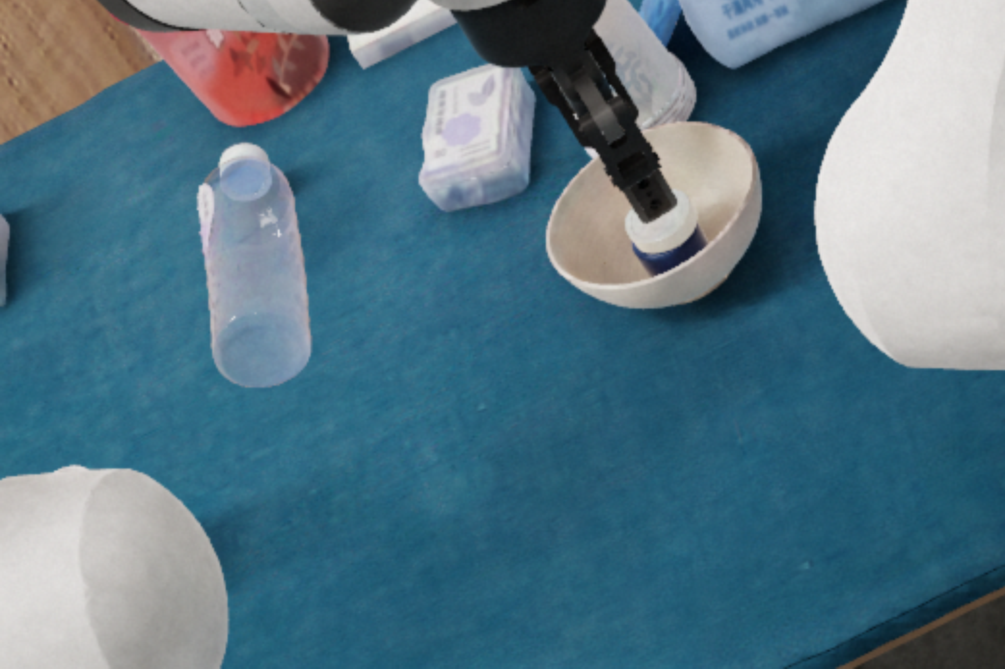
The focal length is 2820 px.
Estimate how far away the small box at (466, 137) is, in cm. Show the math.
True size ~ 6.4 cm
Opposite edges: (422, 133), (530, 143)
Size in the image = sqrt((530 - 422)**2 + (143 - 133)**2) = 108 px
Distance from the camera = focal length * true size / size in the image = 2820 * 6.4 / 108 = 167.1 cm
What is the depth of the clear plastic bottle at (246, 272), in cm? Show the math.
True size ~ 5.5 cm
Opposite edges: (208, 276), (304, 266)
Size in the image = sqrt((304 - 208)**2 + (276 - 266)**2) = 97 px
Distance from the camera = focal length * true size / size in the image = 2820 * 5.5 / 97 = 159.9 cm
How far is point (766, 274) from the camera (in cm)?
149.6
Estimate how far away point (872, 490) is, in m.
1.36
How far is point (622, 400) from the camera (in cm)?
147.8
